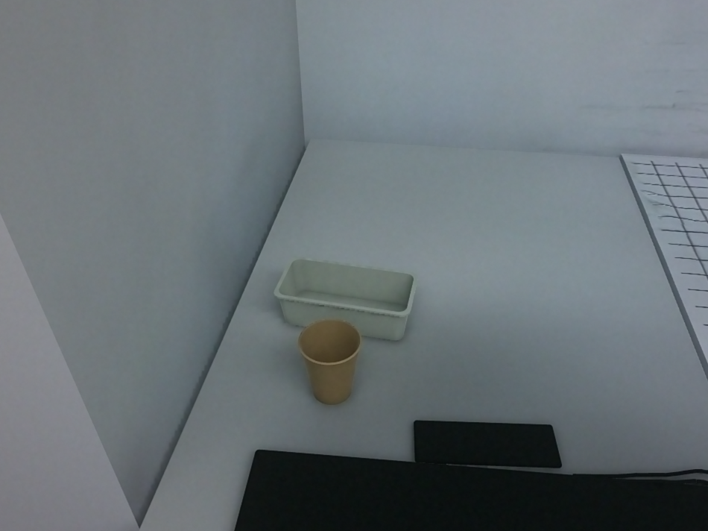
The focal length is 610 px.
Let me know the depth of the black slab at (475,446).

Depth: 72.1 cm.

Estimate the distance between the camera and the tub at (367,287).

It's 91.7 cm away.

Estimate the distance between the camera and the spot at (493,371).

The depth is 82.2 cm.

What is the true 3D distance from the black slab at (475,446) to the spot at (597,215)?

Somewhere around 58.1 cm.

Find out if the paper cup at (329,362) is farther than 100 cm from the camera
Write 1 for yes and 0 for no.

0

